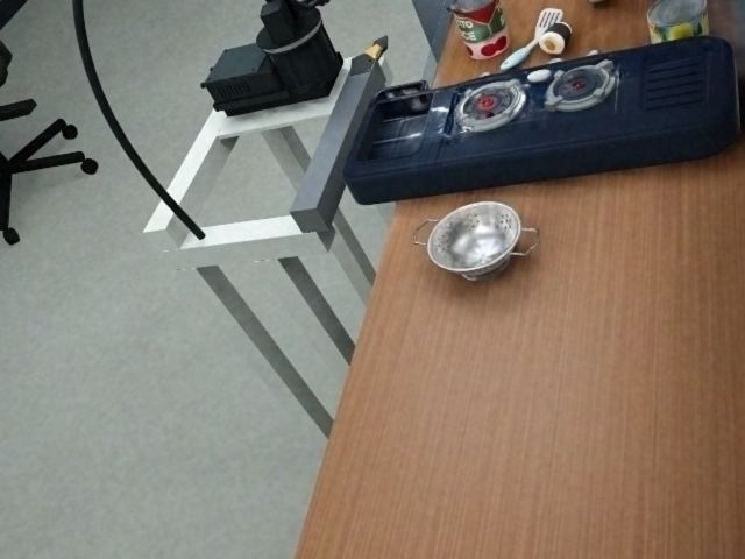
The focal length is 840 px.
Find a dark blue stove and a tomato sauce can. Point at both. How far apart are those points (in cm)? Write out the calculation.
Dark blue stove: pixel (552, 127), depth: about 90.5 cm
Tomato sauce can: pixel (483, 30), depth: about 109.8 cm
Difference across the image: about 16.9 cm
Depth difference = 109.8 - 90.5 = 19.3 cm
Distance = sqrt(difference across the image^2 + depth difference^2) = sqrt(16.9^2 + 19.3^2) = 25.7 cm
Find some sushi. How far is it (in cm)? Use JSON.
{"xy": [550, 40], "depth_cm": 105.1}
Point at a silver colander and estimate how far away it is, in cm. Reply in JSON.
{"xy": [492, 248], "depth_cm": 86.5}
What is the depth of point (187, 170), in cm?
123.8
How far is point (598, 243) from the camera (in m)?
0.823
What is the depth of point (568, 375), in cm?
73.2
